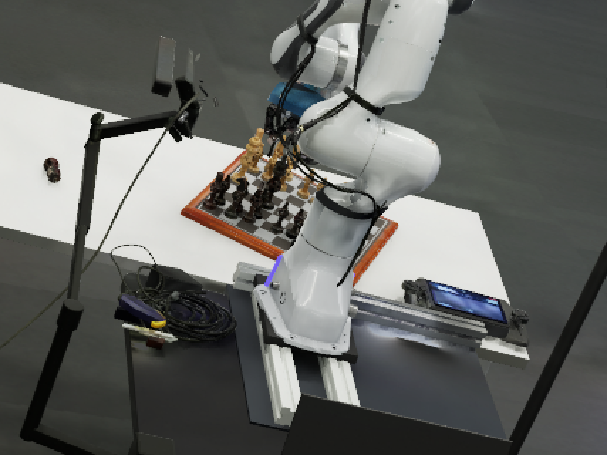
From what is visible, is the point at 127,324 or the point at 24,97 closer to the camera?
the point at 127,324

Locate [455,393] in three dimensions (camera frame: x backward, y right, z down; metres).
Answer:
(-3.681, 0.277, 0.301)

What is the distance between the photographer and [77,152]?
13.438 feet

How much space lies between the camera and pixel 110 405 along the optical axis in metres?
4.70

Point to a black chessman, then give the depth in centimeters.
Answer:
(256, 201), 403.4 centimeters

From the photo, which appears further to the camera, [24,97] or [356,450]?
[24,97]

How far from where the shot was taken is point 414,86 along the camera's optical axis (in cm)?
346.3

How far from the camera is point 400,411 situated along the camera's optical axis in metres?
3.56

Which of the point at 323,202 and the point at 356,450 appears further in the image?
the point at 323,202

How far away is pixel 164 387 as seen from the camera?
3.37 metres

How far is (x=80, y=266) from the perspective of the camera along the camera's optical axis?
3163mm

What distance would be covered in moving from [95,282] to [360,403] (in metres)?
1.74

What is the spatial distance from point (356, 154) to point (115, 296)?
177.4 cm

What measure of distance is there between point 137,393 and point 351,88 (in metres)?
0.64

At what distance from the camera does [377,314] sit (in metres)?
3.79

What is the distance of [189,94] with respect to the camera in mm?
3469

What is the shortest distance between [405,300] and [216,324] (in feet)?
1.86

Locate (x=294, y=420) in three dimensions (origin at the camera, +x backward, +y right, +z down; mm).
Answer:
(-3037, -13, 289)
